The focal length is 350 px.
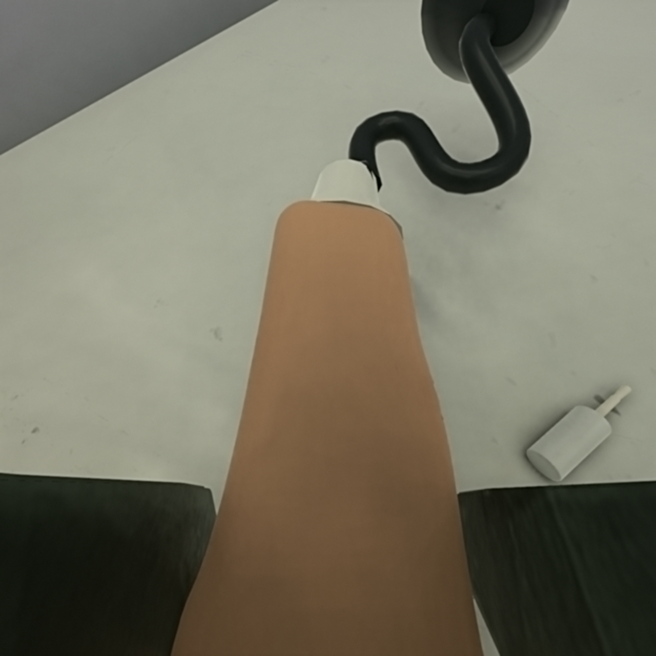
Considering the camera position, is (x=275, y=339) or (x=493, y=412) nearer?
(x=275, y=339)

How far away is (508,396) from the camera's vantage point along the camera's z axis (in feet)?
0.550

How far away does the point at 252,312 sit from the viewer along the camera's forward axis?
7.61 inches

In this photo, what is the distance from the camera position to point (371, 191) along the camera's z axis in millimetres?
106

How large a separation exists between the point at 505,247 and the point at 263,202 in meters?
0.151

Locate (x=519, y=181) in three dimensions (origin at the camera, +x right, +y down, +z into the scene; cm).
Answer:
(12.2, -9.4, 22.3)

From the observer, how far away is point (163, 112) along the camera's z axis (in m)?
0.270

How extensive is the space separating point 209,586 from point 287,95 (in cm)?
30.8

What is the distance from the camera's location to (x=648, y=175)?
220 millimetres

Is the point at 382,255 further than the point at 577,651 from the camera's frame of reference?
Yes

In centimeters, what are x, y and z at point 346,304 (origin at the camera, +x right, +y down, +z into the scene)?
(0.4, -0.5, 8.0)

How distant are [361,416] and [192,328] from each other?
0.147 metres

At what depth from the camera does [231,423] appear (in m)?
0.169

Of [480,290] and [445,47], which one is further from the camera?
[480,290]

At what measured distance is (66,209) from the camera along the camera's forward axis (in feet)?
0.763

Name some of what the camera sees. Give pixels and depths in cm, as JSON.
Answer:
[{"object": "white nail polish cap", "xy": [589, 430], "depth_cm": 14.4}]

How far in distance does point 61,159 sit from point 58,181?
2.3 centimetres

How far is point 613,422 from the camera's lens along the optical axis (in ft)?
0.526
